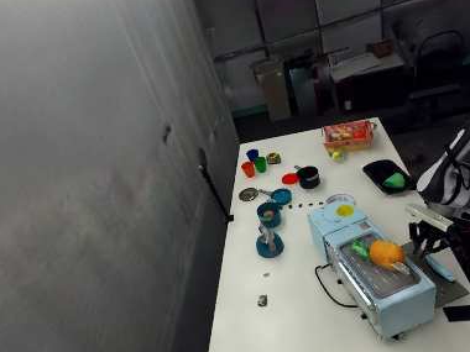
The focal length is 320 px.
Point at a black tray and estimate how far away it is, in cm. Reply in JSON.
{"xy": [390, 167], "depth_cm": 162.2}
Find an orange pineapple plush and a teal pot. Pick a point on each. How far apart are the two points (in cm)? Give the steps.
Orange pineapple plush: pixel (392, 262), depth ≈ 94.4 cm
Teal pot: pixel (276, 219), depth ≈ 151.6 cm
Offset across the image ≈ 23.8 cm
Depth offset = 151.6 - 94.4 = 57.2 cm
Total distance = √(offset across the image² + depth offset²) = √(23.8² + 57.2²) = 62.0 cm
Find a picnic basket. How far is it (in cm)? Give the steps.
Pixel: (351, 126)
Opposite edges: (325, 139), (373, 134)
Size in pixels = √((373 - 325)² + (139 - 134)²) = 48 px
Real size ≈ 26.4 cm
Depth = focal length · real size / size in pixels = 320 · 26.4 / 48 = 176.0 cm
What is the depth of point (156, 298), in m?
1.41
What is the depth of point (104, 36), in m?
1.40
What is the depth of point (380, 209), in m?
1.43
